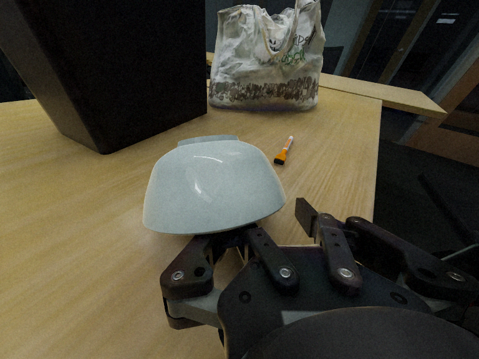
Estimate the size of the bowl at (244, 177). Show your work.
True size ~ 9.9 cm
Opposite edges: (145, 192), (277, 176)
Size in pixels = sqrt((277 - 145)**2 + (192 - 176)**2) = 133 px
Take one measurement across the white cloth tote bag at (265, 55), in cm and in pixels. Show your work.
True size ~ 32.2 cm
Opposite edges: (214, 55), (322, 55)
Size in pixels = 322 - 214 = 108 px
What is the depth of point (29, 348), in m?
0.104
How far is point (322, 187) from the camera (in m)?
0.254
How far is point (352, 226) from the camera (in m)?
0.111
